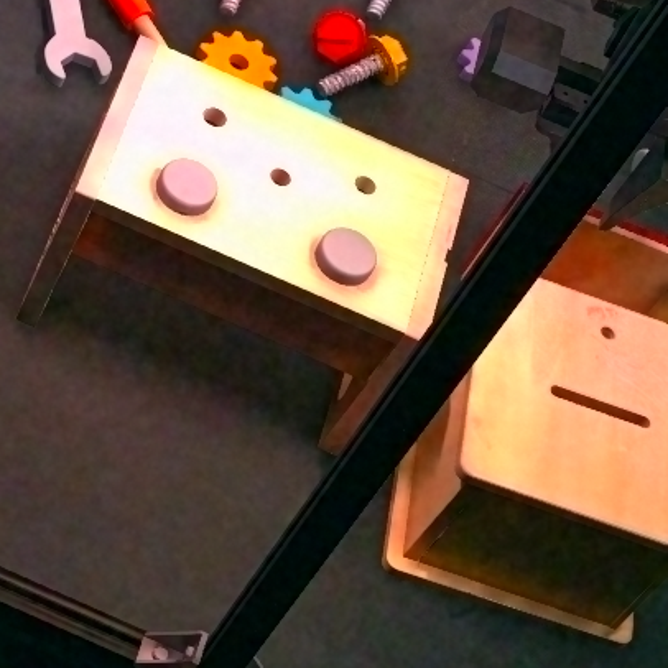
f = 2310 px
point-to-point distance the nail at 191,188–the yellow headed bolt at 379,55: 0.3 m
